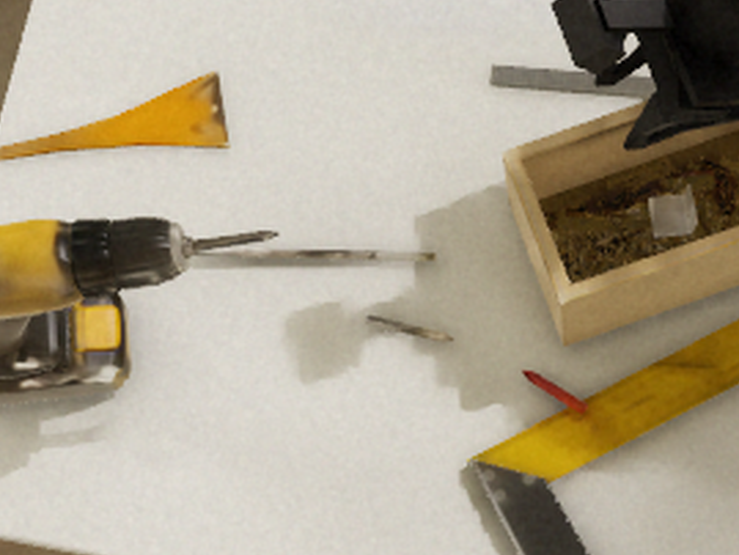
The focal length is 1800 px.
does the point at [652, 157] exceed 6 ft in distance from the camera
(Y/N)
Answer: N.
is the yellow cordless drill at [9, 306] closer than 3 ft to the camera
(Y/N)
Answer: N.
distance from camera to the orange scraper at [141, 125]? Tell me briefly.
Answer: Close to 4.3 ft.
In the actual world, the yellow cordless drill at [9, 306] is how far from the orange scraper at [141, 125]? Tell me briefly.
Answer: It comes to 0.9 ft.
distance from camera to the try square at [553, 537]? Tell me briefly.
Answer: Maybe 3.8 ft.
Distance of the point at [53, 314] from the lens? Tell me briefly.
Answer: 4.0 ft or so.
